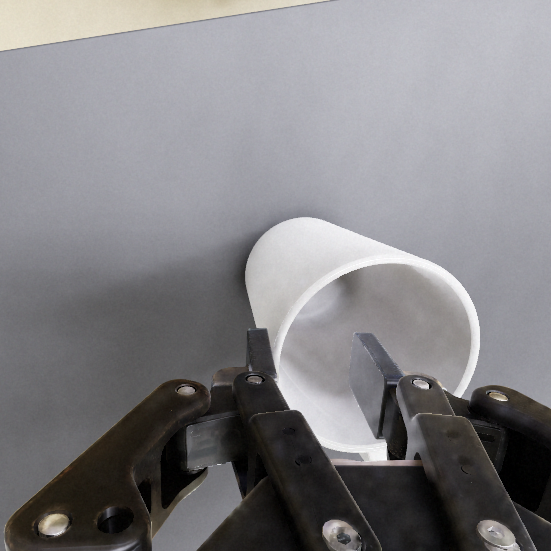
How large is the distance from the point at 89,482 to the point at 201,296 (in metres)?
0.210

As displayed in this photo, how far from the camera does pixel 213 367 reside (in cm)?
30.5

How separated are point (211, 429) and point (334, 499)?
4.7cm

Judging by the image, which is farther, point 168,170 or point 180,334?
point 180,334

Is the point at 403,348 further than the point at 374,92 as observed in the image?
No

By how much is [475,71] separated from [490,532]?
0.903 feet

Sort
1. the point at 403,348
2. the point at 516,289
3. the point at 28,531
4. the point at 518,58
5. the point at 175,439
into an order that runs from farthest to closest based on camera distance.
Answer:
the point at 516,289, the point at 518,58, the point at 403,348, the point at 175,439, the point at 28,531

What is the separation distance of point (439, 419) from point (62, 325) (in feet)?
0.794

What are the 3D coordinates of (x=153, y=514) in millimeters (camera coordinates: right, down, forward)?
(-28, 54, 100)

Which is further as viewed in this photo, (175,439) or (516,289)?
(516,289)

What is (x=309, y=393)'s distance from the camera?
0.220m

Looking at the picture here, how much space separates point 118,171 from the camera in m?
0.260

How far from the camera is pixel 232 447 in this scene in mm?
121

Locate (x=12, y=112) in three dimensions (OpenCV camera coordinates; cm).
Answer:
(-14.0, -8.7, 24.1)

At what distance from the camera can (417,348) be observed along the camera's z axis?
0.223 m

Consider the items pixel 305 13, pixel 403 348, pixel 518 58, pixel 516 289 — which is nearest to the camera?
pixel 403 348

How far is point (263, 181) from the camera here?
277 millimetres

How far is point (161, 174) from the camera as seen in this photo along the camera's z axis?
0.868 feet

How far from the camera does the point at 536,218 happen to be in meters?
0.319

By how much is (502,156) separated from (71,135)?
25.7cm

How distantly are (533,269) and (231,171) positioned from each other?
0.714ft

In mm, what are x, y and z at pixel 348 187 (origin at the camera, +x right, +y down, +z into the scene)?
(44, -53, 289)

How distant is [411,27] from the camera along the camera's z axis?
0.885 feet
